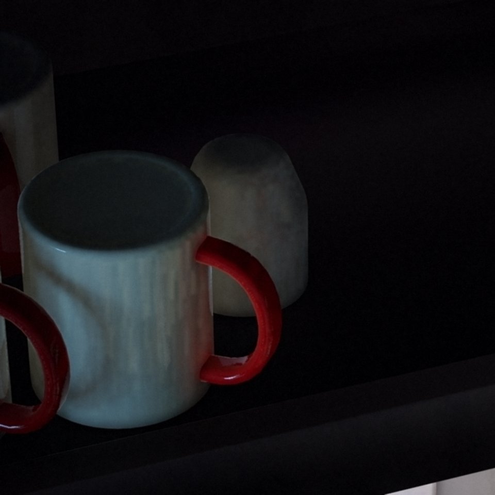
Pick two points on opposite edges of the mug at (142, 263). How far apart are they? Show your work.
Physical size ≈ 11.9 cm
Endpoints: (113, 150), (182, 413)
Size in the image = √((182 - 113)² + (413 - 150)²) = 272 px
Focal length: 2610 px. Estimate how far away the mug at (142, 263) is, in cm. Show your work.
Distance = focal length × physical size / size in the image = 2610 × 11.9 / 272 = 114.2 cm
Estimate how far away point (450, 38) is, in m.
1.407
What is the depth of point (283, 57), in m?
1.390
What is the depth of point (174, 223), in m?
1.098
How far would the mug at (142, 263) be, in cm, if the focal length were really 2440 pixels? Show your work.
Distance = focal length × physical size / size in the image = 2440 × 11.9 / 272 = 106.8 cm
